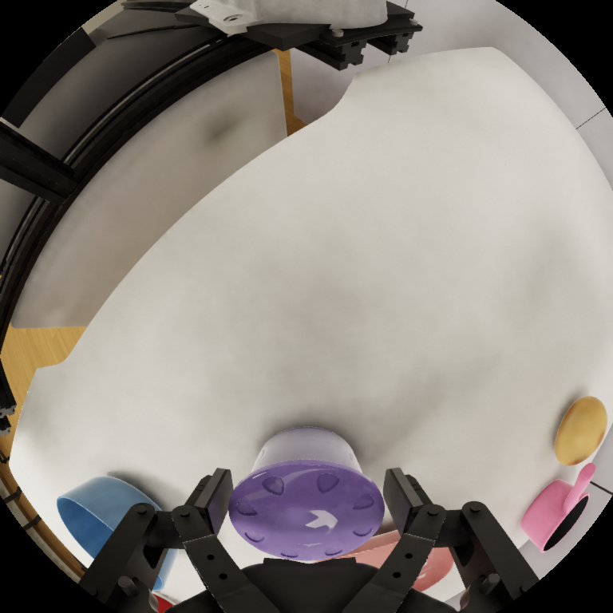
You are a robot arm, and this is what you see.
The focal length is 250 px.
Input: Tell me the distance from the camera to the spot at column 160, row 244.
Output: approx. 5.7 in
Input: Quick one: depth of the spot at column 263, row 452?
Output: approx. 4.8 in
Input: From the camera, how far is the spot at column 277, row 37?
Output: approx. 3.9 in
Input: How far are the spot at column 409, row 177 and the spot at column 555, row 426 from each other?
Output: approx. 11.0 in
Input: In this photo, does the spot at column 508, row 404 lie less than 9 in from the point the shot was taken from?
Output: yes
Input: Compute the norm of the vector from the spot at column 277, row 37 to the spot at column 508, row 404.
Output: approx. 12.8 in
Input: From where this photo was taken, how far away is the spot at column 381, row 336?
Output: approx. 5.6 in
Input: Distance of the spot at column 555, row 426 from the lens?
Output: approx. 5.5 in
